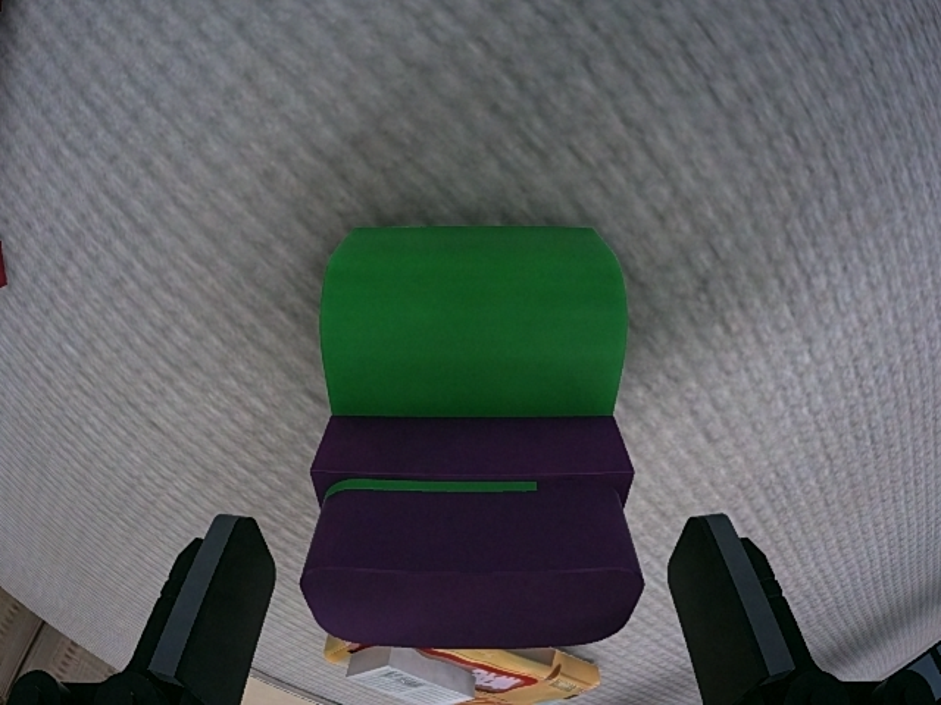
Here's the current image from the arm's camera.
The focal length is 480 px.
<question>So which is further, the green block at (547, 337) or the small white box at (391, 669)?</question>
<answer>the small white box</answer>
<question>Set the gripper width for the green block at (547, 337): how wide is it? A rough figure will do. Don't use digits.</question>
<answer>six centimetres</answer>
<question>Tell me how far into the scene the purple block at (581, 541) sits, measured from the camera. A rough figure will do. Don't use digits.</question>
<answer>seven centimetres</answer>
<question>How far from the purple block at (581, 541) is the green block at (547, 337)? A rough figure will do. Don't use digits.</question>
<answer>four centimetres</answer>
